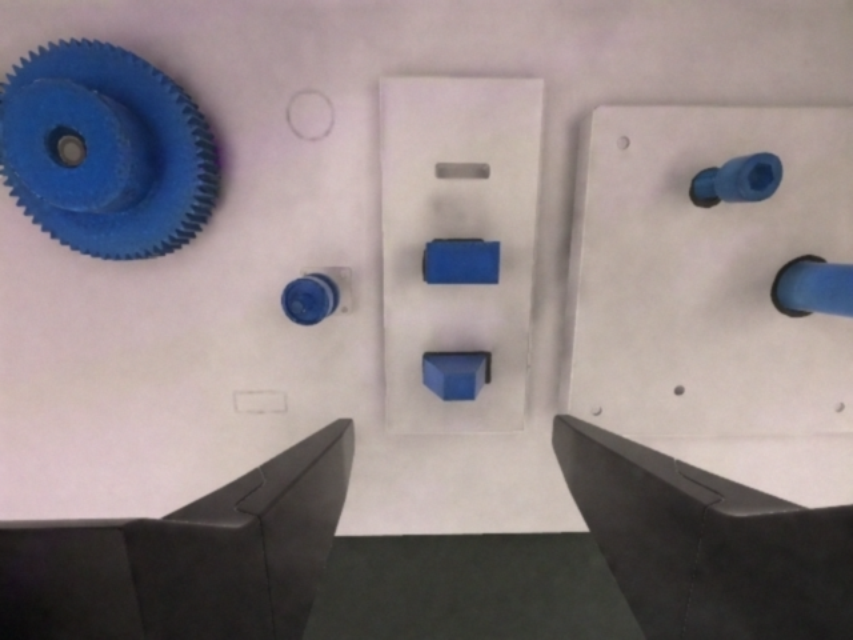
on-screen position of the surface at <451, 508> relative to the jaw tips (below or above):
below
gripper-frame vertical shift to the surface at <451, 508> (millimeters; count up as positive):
-50
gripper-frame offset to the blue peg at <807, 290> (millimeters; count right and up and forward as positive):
+113, +41, +13
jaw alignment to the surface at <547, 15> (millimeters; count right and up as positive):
+30, +125
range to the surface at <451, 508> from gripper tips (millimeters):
58
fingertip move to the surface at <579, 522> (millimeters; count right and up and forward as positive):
+56, -58, +29
